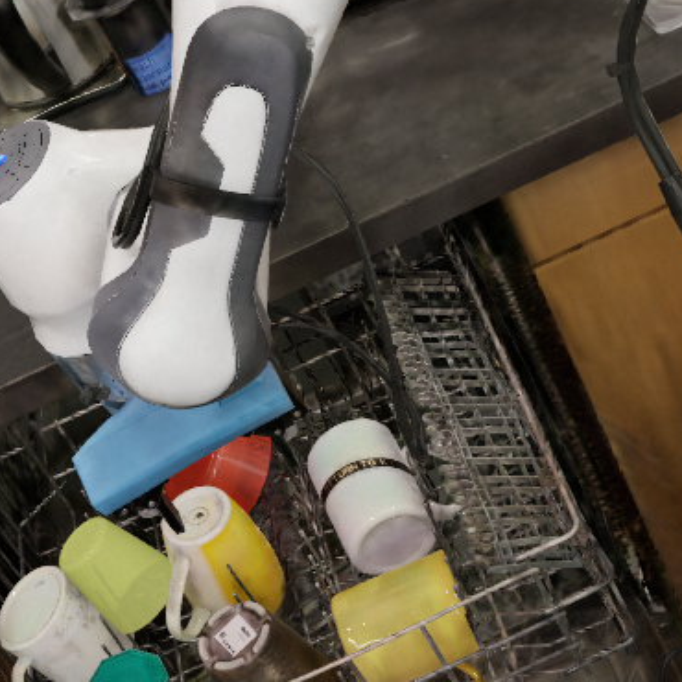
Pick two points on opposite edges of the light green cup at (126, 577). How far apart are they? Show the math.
Physical size ≈ 10.2 cm
Edges: (77, 529), (160, 611)
Size in pixels = √((160 − 77)² + (611 − 529)²) = 117 px
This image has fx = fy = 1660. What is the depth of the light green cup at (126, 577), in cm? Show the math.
Depth = focal length × physical size / size in pixels = 1660 × 10.2 / 117 = 144.7 cm
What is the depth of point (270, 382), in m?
1.010
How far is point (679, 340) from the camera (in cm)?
159.4
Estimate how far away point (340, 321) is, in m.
2.226
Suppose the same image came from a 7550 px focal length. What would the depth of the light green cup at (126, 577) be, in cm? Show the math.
Depth = focal length × physical size / size in pixels = 7550 × 10.2 / 117 = 658.2 cm
